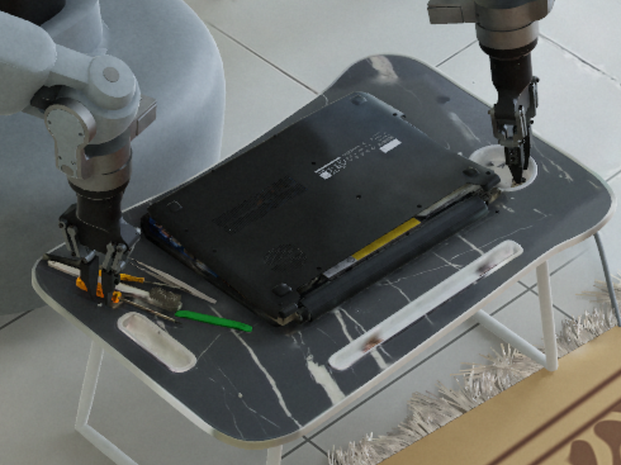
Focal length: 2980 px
From the lens, the spot at pixel <278, 207> is about 350 cm away.
The spot at pixel <207, 70> sits 378 cm from the camera.
In this image, the depth of the green plastic spudger seen at <203, 319> is roughly 339 cm.
The scene depth at the silver tweezers seen at <167, 276> is 343 cm.
Looking through the camera, the black laptop seen at <255, 204> is about 350 cm away.
A straight line from the silver tweezers seen at <167, 276> to the spot at pixel <298, 200> would be 19 cm long.
The z-distance from the camera to the spot at pixel <138, 138> is 367 cm.
The camera is separated from the white cleaning brush seen at <153, 298> by 341 cm.
